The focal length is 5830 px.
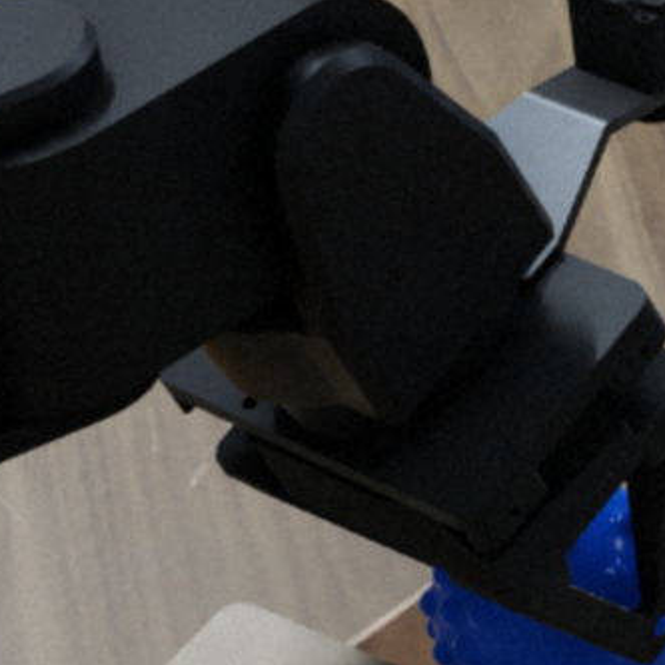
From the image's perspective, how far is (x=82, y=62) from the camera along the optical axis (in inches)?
44.40

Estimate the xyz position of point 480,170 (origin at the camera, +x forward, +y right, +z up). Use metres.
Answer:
(1.188, 0.030, 0.033)

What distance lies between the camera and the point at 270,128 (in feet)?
3.78

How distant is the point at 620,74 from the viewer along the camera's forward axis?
1261 millimetres

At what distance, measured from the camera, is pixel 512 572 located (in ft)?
4.00

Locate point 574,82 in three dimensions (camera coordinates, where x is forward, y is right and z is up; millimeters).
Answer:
(1266, 52, 54)

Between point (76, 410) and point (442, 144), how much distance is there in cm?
9.4

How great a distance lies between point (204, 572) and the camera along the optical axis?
151.5 centimetres

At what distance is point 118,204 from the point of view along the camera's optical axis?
1.13m

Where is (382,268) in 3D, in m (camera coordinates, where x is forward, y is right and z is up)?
(1.177, 0.010, 0.013)

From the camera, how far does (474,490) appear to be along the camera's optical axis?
120.3 centimetres

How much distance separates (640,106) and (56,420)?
17.0 centimetres

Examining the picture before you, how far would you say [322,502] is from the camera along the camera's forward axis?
1.25 metres

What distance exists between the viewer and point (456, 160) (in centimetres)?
118.2

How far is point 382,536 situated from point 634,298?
7.7cm
